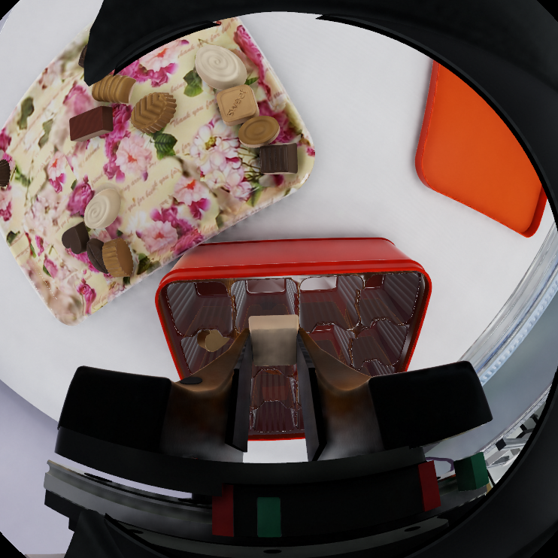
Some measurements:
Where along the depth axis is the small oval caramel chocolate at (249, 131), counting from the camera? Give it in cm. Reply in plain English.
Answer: Depth: 14.5 cm.
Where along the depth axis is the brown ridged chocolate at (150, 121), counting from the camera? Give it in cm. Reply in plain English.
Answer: Depth: 13.7 cm.
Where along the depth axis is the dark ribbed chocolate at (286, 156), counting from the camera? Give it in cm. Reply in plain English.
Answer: Depth: 14.8 cm.
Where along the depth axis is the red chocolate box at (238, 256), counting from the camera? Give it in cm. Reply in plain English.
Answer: Depth: 17.0 cm.
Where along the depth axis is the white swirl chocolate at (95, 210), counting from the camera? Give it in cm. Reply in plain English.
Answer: Depth: 16.1 cm.
